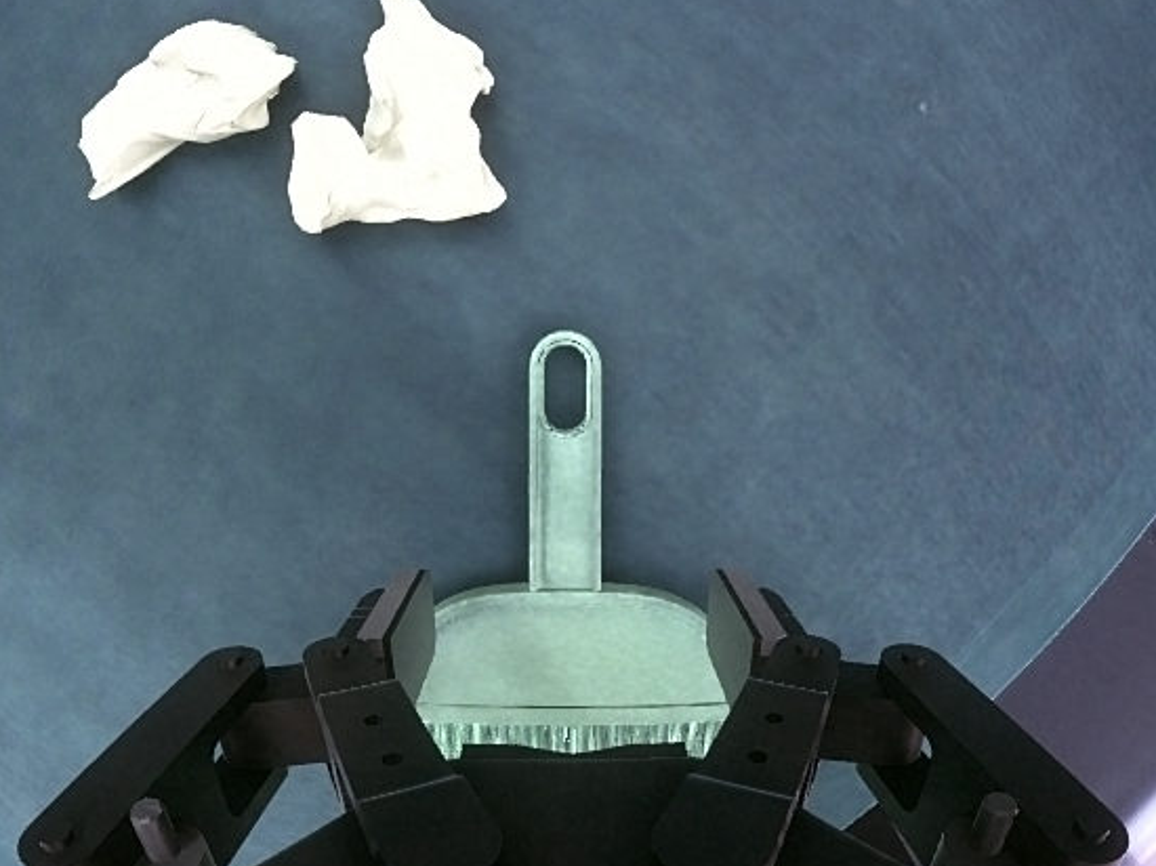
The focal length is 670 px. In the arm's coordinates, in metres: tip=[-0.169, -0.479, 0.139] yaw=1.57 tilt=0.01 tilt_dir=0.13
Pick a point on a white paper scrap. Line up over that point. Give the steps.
White paper scrap: at (200, 97)
Going straight down, the gripper lands at: (569, 535)
Gap right in the image ~ -0.107 m
Gap up in the image ~ 0.135 m
Image right, in the arm's axes = (cos(yaw), sin(yaw)) = (cos(1.57), sin(1.57)) = (0.001, 1.000)
Image up, in the arm's axes = (-sin(yaw), cos(yaw)) = (-1.000, 0.001)
Move = gap right * image right + gap up * image up = -0.107 * (0.001, 1.000) + 0.135 * (-1.000, 0.001) = (-0.135, -0.107) m
Goal = tip + move = (-0.169, -0.479) + (-0.135, -0.107) = (-0.304, -0.586) m
Distance to move = sqrt((-0.135)**2 + (-0.107)**2) = 0.172 m
Lined up before the move (within 0.02 m)? 0.172 >= 0.02, so no
